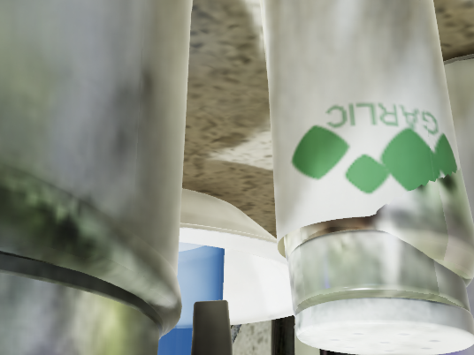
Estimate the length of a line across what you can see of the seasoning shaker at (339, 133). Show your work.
Physical size ≈ 4.4 cm
Edge pixels: (271, 138), (453, 125)
Size in the image = √((453 - 271)² + (138 - 125)²) = 182 px
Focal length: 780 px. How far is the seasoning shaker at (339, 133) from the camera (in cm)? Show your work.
Depth = focal length × physical size / size in the image = 780 × 4.4 / 182 = 18.9 cm
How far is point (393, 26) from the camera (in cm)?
19.1
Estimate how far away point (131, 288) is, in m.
0.166
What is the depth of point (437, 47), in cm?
20.1
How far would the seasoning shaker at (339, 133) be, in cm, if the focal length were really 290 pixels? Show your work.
Depth = focal length × physical size / size in the image = 290 × 4.4 / 182 = 7.0 cm
